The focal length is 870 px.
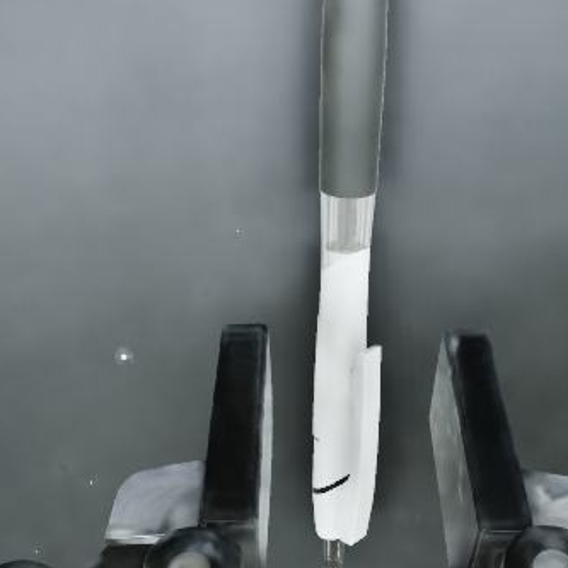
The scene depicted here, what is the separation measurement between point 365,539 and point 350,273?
0.228 feet

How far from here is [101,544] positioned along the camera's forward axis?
196 millimetres

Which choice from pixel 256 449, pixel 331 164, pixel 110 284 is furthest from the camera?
pixel 110 284

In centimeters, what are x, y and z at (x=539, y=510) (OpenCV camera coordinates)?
(3.3, 2.9, 11.1)

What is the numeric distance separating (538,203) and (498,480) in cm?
6.9

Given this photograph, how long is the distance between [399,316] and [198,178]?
48mm

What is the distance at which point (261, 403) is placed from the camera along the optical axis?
122mm

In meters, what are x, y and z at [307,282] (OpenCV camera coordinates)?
(0.005, 0.000, 0.171)

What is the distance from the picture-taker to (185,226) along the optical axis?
0.167 metres

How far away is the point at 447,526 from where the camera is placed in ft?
0.416

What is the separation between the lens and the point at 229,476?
0.367ft

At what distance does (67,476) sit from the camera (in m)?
0.189

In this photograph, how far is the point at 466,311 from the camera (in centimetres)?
17.3

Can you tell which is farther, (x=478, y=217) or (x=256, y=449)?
(x=478, y=217)

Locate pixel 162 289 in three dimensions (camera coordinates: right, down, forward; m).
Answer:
(-0.024, 0.001, 0.172)

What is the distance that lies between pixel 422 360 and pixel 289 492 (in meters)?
0.042

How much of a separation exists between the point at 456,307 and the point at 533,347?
1.8 centimetres

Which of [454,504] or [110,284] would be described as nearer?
[454,504]

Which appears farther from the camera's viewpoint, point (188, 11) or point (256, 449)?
point (188, 11)

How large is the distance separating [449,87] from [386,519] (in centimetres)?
9.5

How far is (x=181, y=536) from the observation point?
102mm

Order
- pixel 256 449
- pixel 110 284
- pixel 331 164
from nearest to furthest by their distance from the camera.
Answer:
1. pixel 256 449
2. pixel 331 164
3. pixel 110 284

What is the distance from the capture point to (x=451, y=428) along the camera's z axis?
0.411 feet
